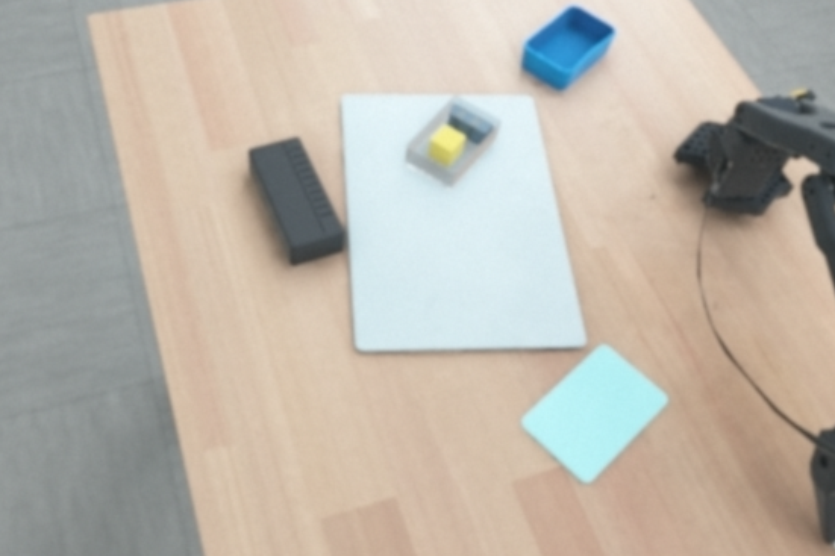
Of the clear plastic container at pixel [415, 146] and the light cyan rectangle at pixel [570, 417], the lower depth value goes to the light cyan rectangle.
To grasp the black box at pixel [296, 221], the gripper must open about 57 mm.
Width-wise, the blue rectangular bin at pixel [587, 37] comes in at 67 mm.
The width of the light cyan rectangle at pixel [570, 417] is 70 mm.
